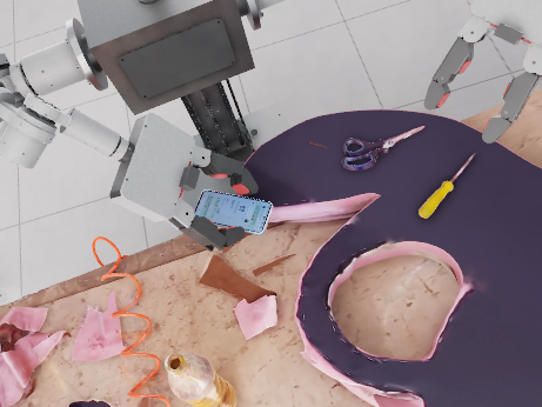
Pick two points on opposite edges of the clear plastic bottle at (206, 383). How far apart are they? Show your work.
Actual size ~ 6.8 cm
Edges: (188, 402), (216, 374)
Size in pixels = sqrt((216 - 188)**2 + (402 - 374)**2) = 40 px
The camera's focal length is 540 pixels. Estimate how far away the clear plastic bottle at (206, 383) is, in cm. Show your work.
Distance = focal length * actual size / size in pixels = 540 * 6.8 / 40 = 91.8 cm
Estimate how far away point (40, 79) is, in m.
1.182
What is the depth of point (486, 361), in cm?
98.9
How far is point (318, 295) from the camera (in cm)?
109.9
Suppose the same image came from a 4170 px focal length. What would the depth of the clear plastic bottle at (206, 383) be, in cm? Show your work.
Distance = focal length * actual size / size in pixels = 4170 * 6.8 / 40 = 708.9 cm
